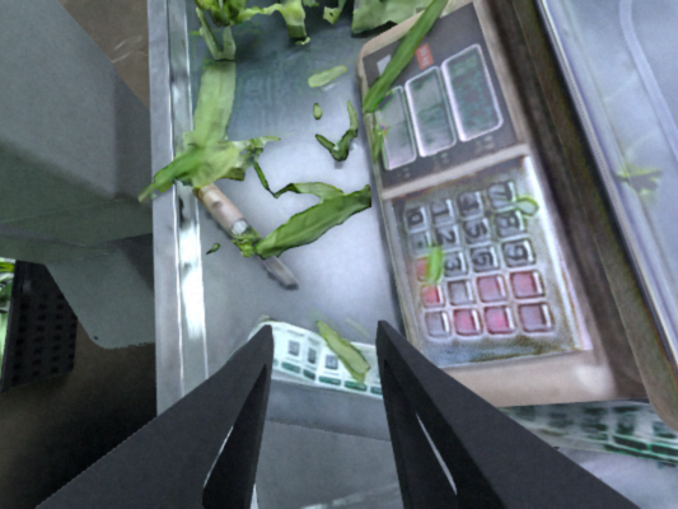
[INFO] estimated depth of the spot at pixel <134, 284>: 550 mm
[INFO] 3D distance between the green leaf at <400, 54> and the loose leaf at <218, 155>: 185 mm
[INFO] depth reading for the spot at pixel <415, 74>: 234 mm
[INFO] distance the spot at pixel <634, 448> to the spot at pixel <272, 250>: 317 mm
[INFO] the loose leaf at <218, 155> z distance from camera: 227 mm
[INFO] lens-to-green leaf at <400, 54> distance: 239 mm
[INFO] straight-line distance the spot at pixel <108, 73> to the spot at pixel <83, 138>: 112 mm
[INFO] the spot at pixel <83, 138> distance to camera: 229 mm
